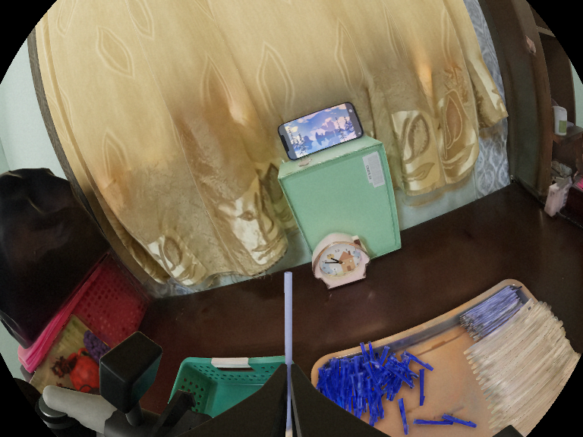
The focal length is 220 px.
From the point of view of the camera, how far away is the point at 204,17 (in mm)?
276

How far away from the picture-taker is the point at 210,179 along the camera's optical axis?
1.198 feet

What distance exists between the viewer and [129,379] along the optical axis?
6.8 cm

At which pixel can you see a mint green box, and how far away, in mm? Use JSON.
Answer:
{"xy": [363, 187], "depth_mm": 394}

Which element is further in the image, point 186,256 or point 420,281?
point 186,256

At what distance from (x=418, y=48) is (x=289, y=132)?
1.098 feet

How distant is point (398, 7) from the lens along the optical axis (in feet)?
0.841

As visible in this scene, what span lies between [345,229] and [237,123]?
0.288m

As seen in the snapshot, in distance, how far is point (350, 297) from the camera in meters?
0.407

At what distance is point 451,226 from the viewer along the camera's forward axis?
0.437m

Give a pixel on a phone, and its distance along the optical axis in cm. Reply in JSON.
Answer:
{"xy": [331, 131], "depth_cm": 41.3}

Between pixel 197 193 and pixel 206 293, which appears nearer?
pixel 197 193

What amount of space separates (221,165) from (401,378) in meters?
0.432

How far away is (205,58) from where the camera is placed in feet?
0.904

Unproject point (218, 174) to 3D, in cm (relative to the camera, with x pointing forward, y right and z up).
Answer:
(36.0, -12.6, 7.5)

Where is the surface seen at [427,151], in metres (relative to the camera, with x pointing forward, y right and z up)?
(0.363, 0.265, 0.131)

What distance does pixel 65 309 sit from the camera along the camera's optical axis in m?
0.291

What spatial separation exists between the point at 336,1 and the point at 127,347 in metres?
0.521

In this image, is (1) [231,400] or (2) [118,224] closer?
(1) [231,400]

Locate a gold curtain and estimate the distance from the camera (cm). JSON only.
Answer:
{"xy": [195, 212], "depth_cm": 49.0}

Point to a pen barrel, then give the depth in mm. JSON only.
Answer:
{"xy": [507, 341], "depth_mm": 164}
